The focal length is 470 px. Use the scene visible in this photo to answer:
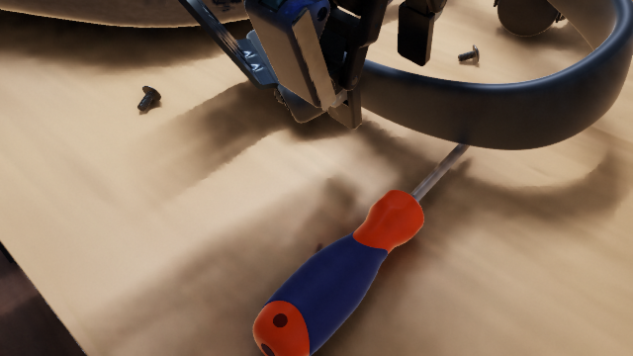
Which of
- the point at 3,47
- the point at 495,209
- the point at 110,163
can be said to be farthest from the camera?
the point at 3,47

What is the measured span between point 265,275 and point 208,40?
0.267 metres

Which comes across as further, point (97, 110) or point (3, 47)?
point (3, 47)

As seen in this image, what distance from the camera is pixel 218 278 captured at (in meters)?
0.235

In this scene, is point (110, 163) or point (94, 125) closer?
point (110, 163)

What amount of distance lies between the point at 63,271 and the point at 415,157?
213 millimetres

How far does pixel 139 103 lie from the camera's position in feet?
1.114

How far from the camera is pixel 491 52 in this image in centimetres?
40.3

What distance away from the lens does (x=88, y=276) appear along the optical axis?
23.7cm

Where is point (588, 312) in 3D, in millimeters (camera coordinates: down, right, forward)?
(63, 128, 219)

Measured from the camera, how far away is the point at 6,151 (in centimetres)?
31.0

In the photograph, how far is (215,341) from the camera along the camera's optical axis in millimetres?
210

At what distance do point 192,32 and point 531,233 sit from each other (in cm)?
34.0

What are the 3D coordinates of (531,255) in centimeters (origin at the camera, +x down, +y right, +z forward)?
(4.1, 11.2, 24.4)

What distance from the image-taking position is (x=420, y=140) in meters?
0.315

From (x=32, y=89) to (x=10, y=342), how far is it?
2.928ft

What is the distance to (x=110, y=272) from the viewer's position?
0.782 ft

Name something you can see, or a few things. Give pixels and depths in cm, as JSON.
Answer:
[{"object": "black armrest", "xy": [542, 123], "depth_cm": 25.0}, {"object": "black screw", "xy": [153, 92], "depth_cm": 34.5}]
